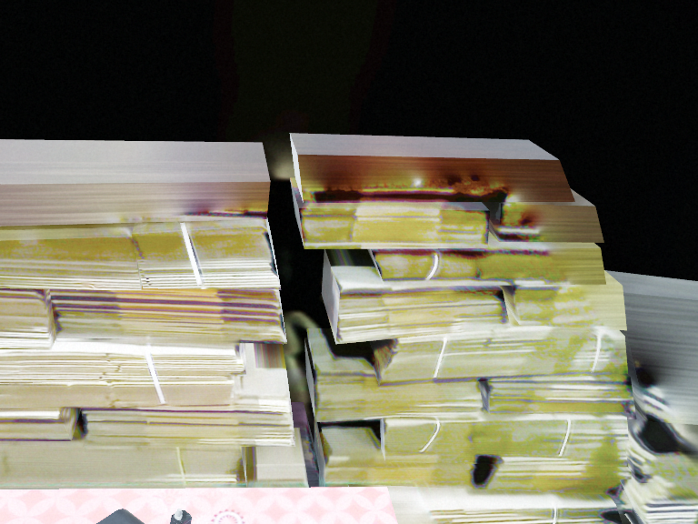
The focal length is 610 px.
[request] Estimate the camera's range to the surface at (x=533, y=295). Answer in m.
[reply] 1.63
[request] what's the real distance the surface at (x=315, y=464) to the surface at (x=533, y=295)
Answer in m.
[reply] 0.84
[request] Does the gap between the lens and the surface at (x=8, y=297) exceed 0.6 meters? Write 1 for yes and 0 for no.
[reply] 1
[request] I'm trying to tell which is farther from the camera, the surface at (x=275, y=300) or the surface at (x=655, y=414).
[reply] surface at (x=655, y=414)
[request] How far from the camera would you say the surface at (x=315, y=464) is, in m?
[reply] 1.87
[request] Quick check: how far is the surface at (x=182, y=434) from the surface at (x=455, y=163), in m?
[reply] 0.91
